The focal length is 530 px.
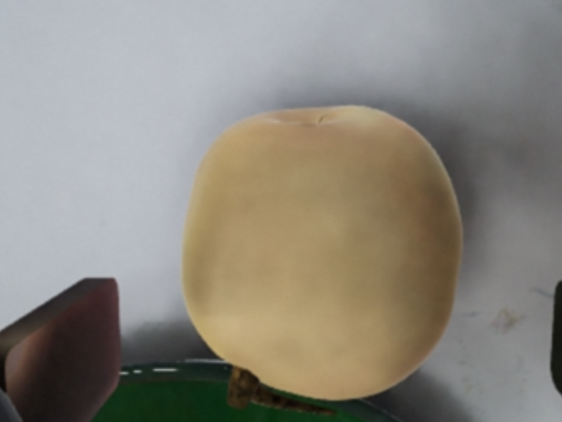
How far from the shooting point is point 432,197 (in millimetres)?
128

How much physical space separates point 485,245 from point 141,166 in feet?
0.40

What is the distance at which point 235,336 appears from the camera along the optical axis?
13.0 cm

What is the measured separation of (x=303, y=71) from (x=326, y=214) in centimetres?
5.9

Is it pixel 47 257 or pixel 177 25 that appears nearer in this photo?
pixel 177 25

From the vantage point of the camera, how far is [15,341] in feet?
0.23

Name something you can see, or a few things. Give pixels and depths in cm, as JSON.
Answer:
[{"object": "pale yellow fruit", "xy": [329, 194], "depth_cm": 12.0}]

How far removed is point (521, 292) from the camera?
189 mm

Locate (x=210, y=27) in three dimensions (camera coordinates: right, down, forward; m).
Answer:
(-0.020, -0.054, 0.156)

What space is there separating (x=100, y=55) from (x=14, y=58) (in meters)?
0.03

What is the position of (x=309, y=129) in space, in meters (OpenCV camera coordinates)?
(0.007, -0.019, 0.125)

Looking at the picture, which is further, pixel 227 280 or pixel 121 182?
pixel 121 182

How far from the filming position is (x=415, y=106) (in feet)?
0.53

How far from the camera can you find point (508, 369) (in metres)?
0.20

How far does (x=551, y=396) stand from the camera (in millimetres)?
210

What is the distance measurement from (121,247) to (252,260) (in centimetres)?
8.4

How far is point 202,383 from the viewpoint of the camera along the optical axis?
0.702 ft
